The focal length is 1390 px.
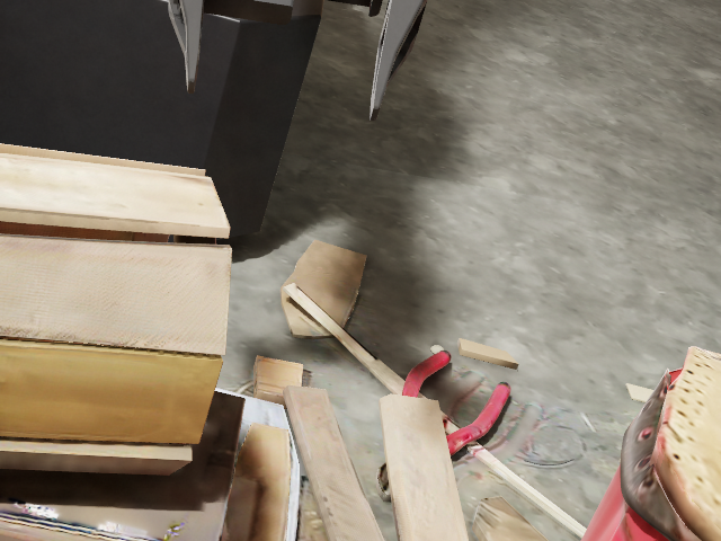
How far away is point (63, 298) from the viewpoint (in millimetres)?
706

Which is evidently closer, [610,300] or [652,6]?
[610,300]

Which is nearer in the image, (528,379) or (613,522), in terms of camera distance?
(613,522)

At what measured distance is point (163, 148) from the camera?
112.5 centimetres

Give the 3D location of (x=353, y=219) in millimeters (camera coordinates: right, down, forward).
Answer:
(-7, -51, 1377)

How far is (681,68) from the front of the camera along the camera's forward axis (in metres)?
2.092

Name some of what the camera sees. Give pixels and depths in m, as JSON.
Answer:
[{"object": "small light wood block", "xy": [278, 379], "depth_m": 1.085}, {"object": "thin pale stick", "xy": [379, 366], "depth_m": 1.150}, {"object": "red handled pliers", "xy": [463, 435], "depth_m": 1.082}, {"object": "wooden slat", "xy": [439, 513], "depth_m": 0.990}]

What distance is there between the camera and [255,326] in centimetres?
116.3

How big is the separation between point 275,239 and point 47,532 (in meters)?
0.585

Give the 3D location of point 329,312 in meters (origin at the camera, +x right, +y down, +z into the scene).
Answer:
(-0.027, 0.037, 1.206)

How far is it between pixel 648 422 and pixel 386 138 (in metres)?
0.913

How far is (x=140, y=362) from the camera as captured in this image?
72.1cm

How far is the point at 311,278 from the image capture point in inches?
49.07

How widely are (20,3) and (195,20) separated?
0.360 m

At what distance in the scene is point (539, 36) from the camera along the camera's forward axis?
202.7cm

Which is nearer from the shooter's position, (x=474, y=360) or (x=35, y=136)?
(x=35, y=136)

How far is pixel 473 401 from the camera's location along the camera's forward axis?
3.808 ft

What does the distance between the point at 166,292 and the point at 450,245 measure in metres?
0.691
